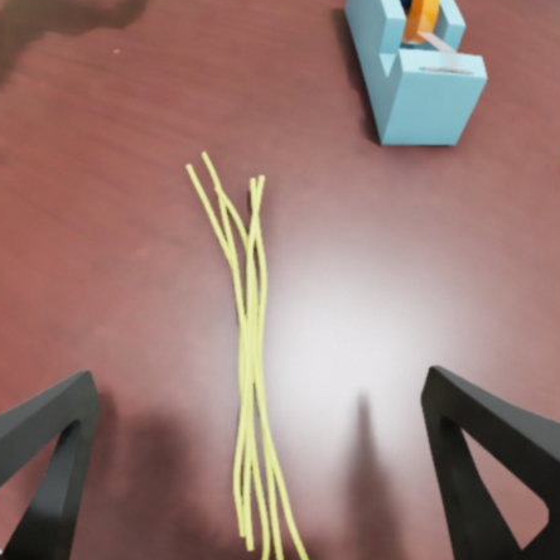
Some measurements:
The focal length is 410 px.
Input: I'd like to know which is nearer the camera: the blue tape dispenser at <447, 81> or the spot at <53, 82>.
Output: the blue tape dispenser at <447, 81>
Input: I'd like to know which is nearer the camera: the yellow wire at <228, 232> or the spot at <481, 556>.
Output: the spot at <481, 556>
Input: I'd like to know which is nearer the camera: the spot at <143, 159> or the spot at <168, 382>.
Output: the spot at <168, 382>
